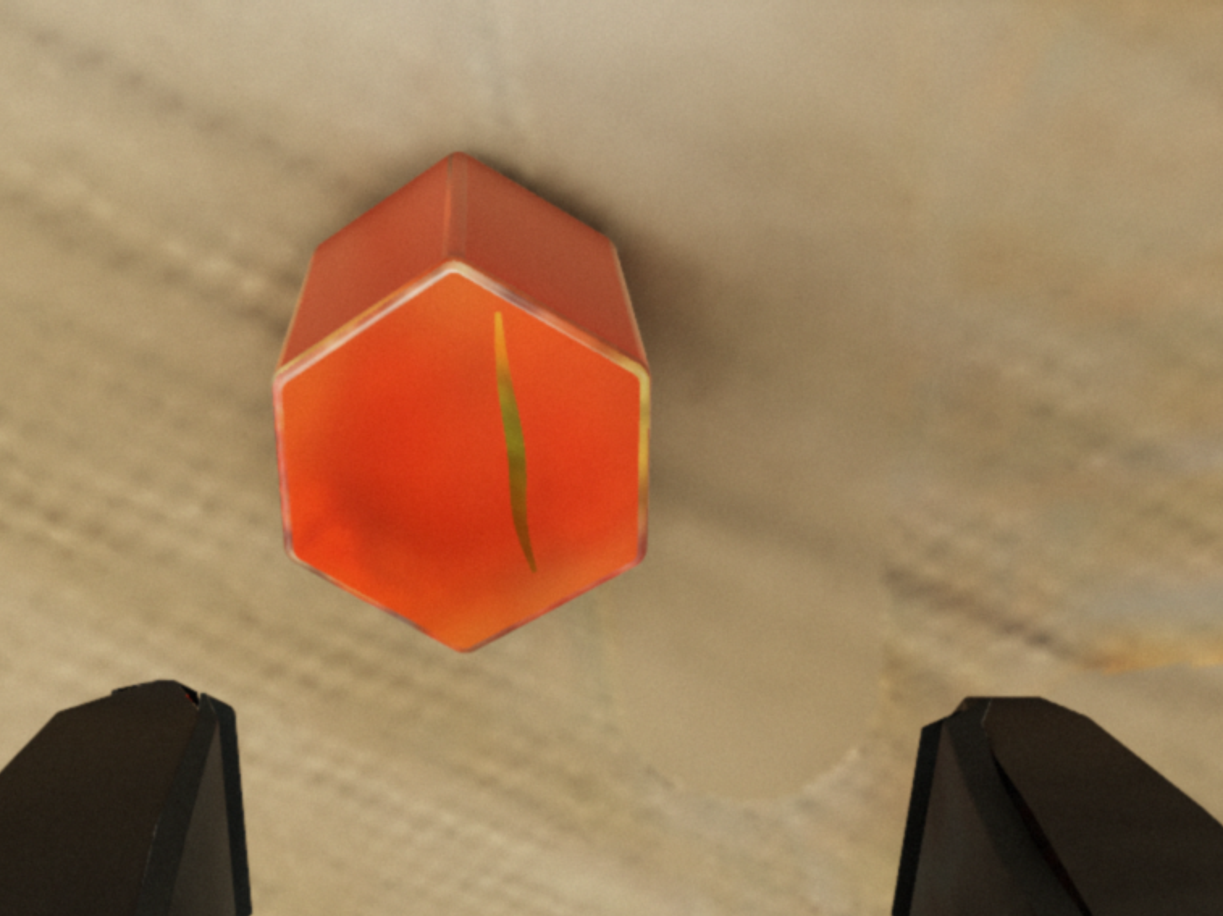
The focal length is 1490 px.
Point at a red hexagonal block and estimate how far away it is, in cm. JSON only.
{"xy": [503, 317], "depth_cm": 13.9}
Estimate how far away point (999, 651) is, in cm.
20.5
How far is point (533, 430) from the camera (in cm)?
14.4
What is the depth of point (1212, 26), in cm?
16.8
